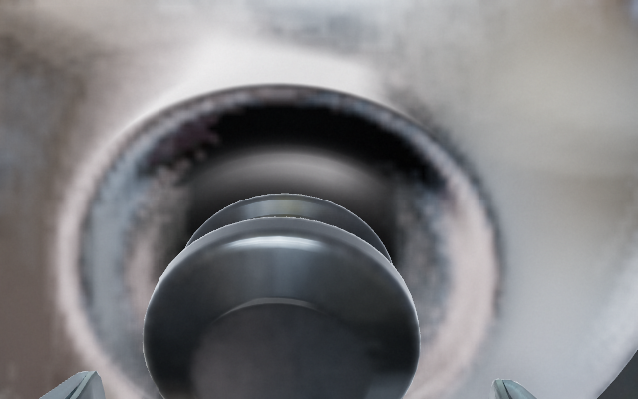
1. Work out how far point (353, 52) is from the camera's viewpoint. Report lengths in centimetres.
From where the picture was taken, point (353, 52) is about 8.8 cm away.
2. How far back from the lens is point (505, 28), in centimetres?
The camera is separated from point (505, 28) by 9.0 cm.
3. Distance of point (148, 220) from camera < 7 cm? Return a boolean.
false
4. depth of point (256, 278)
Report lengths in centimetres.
The camera is separated from point (256, 278) by 8.4 cm.
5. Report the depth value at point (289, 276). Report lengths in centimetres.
In this image, the depth of point (289, 276) is roughly 8.4 cm.
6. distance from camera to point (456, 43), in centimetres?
Point (456, 43) is at a depth of 8.9 cm.
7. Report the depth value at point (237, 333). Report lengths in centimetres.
From the lens, point (237, 333) is about 8.6 cm away.
